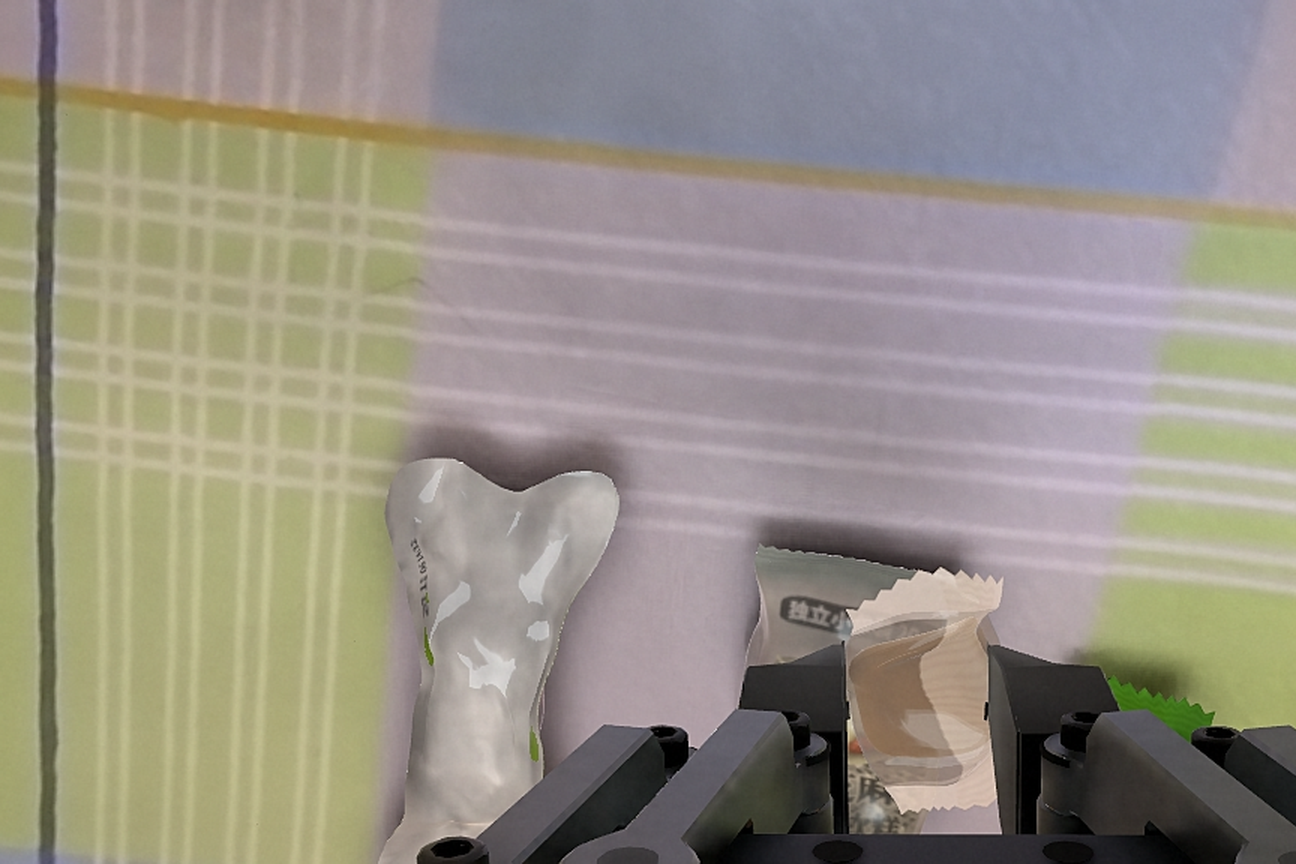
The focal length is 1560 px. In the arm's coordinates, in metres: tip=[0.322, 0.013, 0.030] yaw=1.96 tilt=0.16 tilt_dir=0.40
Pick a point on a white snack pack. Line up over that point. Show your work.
White snack pack: pixel (506, 620)
Spot straight below the gripper: (896, 479)
Error right in the picture: about -0.073 m
Error up in the picture: about -0.021 m
Picture right, in the arm's axes = (cos(yaw), sin(yaw)) = (cos(1.96), sin(1.96)) = (-0.379, 0.925)
Picture up, in the arm's axes = (-sin(yaw), cos(yaw)) = (-0.925, -0.379)
Move = error right * picture right + error up * picture up = -0.073 * (-0.379, 0.925) + (-0.021) * (-0.925, -0.379) = (0.047, -0.060) m
Goal = tip + move = (0.322, 0.013) + (0.047, -0.060) = (0.369, -0.047) m
Distance to move = sqrt(0.047^2 + (-0.060)^2) = 0.076 m
Lined up to begin with (within 0.02 m)? 0.076 >= 0.02, so no
